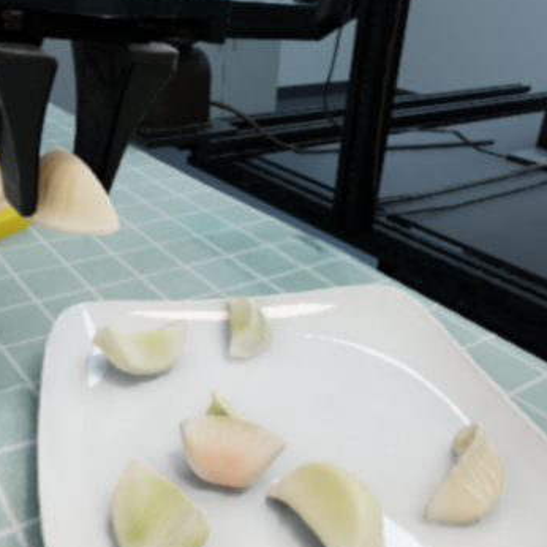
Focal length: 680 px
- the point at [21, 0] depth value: 22.6 cm
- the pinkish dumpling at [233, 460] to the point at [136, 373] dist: 9.6 cm
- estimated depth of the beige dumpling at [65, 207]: 27.5 cm
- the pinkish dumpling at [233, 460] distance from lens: 29.0 cm
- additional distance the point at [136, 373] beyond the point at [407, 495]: 5.5 cm
